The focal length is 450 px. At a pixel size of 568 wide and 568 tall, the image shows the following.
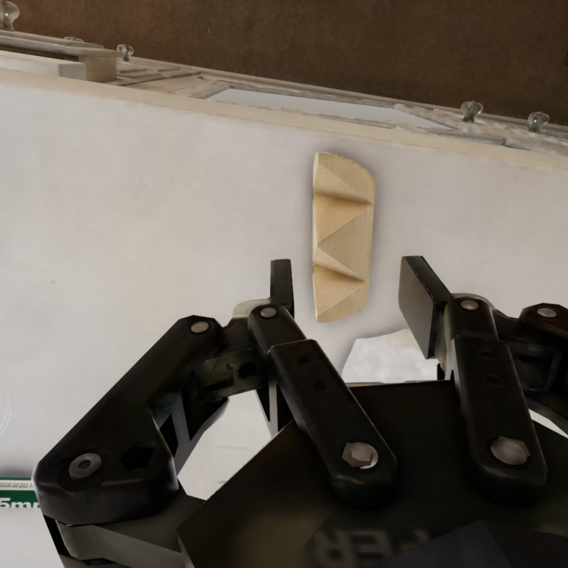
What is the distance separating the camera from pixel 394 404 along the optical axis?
0.095 m

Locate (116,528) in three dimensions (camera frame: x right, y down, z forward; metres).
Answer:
(-0.029, 0.042, 0.077)

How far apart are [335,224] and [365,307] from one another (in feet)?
0.192

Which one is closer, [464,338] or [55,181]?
[464,338]

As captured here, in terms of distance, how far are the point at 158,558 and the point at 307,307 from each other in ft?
0.520

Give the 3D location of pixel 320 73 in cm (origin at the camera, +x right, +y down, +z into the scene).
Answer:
(9.4, -53.9, 115.9)

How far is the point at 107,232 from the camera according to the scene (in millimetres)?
208

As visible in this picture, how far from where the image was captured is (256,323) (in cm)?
12.0

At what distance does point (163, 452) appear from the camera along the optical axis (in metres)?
0.081

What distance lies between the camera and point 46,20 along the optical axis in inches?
43.06

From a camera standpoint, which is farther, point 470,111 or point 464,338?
point 470,111

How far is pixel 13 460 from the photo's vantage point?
0.268m

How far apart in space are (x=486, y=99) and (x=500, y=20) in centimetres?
18.0

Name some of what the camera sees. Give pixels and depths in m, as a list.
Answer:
- light brown wooden block (349, 265): 0.191 m

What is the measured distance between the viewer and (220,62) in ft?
3.749

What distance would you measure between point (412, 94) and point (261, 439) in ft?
3.764

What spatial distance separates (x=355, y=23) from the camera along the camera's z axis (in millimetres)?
1111

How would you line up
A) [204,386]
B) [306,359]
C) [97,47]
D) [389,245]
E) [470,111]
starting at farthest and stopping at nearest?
[470,111] > [97,47] > [389,245] > [204,386] > [306,359]
